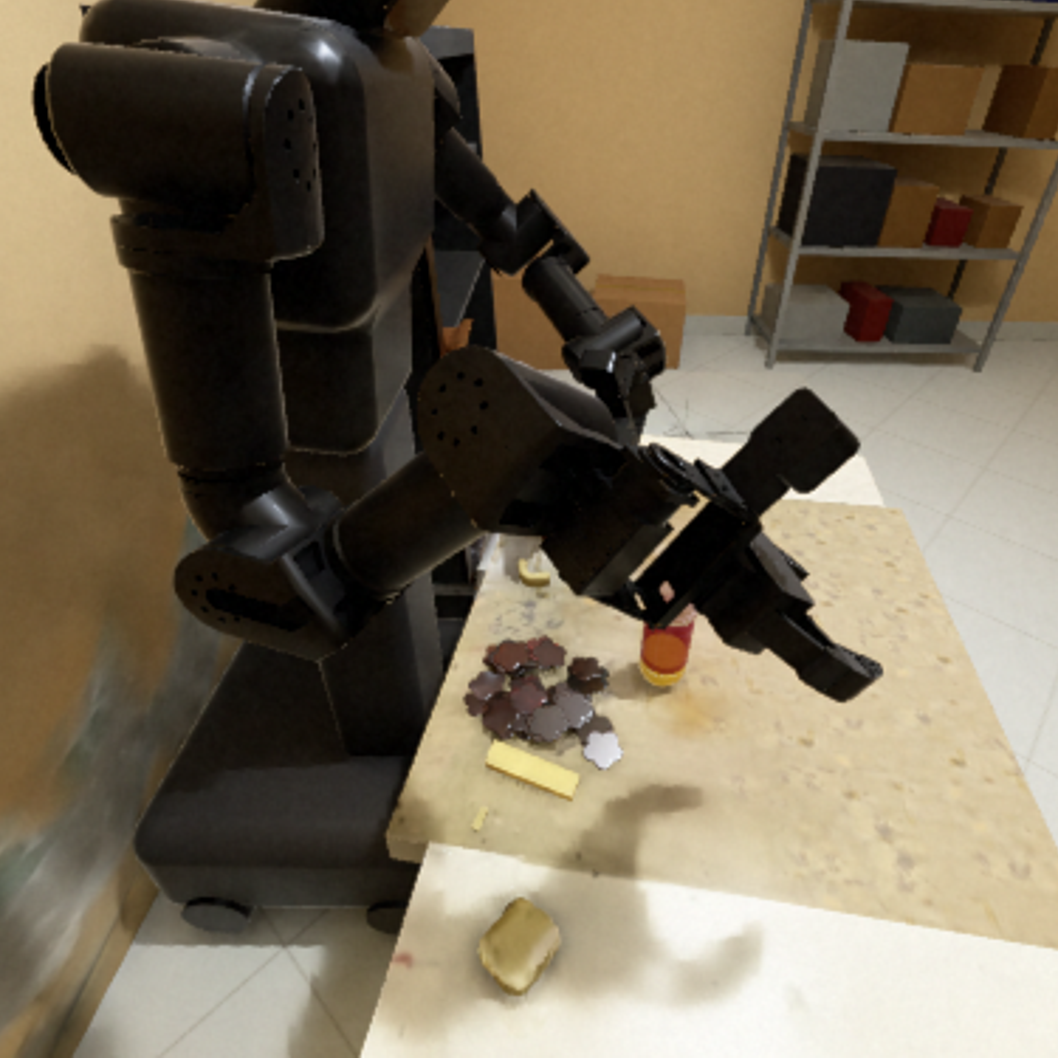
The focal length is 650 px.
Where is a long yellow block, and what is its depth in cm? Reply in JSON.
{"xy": [545, 780], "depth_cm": 63.3}
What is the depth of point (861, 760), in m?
0.676
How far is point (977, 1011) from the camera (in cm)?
50.2
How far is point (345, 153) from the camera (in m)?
0.490
